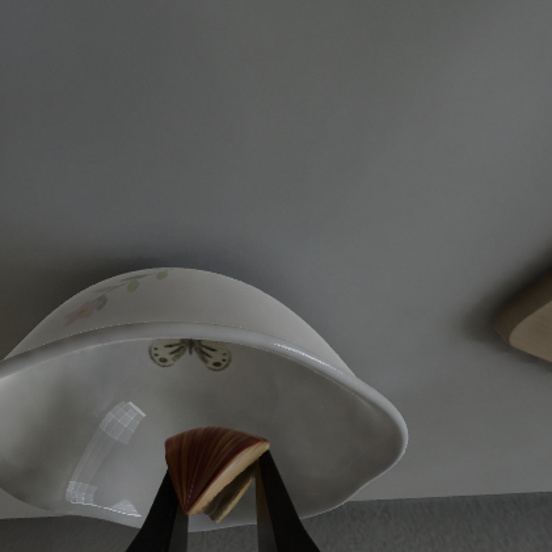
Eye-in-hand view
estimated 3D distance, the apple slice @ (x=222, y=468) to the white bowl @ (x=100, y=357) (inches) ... 3.1
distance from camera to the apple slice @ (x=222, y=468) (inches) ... 2.4
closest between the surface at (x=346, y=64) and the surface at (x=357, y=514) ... surface at (x=346, y=64)
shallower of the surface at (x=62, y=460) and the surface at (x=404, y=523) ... surface at (x=62, y=460)
